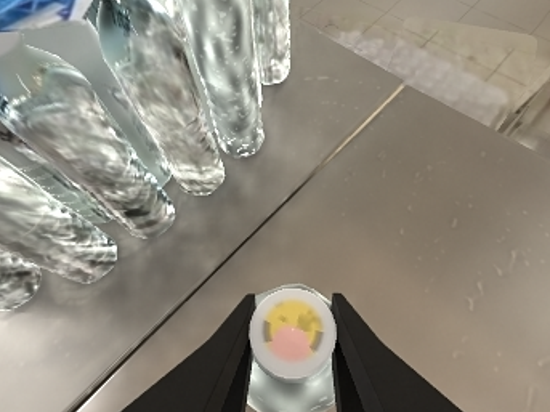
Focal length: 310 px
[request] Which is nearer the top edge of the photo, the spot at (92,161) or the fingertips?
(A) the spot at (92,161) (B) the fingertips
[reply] A
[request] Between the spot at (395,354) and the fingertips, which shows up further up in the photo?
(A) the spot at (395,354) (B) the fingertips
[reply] B
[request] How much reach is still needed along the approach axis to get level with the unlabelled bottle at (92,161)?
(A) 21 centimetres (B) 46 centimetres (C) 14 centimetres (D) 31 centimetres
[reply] C
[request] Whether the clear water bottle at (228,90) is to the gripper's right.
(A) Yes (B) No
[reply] B
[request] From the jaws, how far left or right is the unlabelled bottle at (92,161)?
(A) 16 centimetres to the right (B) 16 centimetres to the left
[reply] B
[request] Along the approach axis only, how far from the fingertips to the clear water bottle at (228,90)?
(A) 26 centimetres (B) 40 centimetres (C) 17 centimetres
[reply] A
